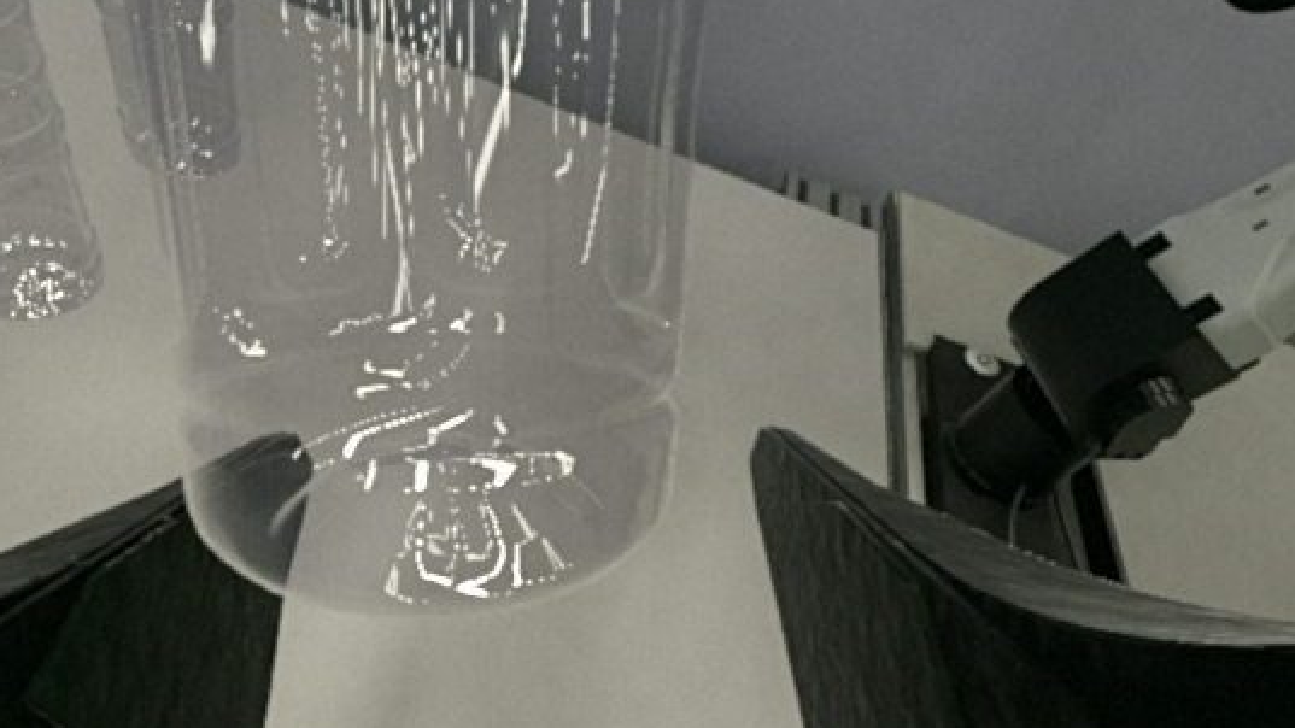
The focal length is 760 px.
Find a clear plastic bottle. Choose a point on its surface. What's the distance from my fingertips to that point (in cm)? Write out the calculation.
Where the fingertips would meet: pixel (521, 411), depth ≈ 13.7 cm
Clear plastic bottle: pixel (394, 348), depth ≈ 7.3 cm
Forward = object depth − fingertip depth = 7.3 − 13.7 = -6.4 cm
Right of the fingertips ≈ -0.8 cm
Down from the fingertips ≈ -0.3 cm
Total distance = √(forward² + right² + down²) = √((-6.4)² + (-0.8)² + (-0.3)²) = 6.5 cm
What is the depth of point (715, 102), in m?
0.648
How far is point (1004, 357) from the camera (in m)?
0.540
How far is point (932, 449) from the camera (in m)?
0.471
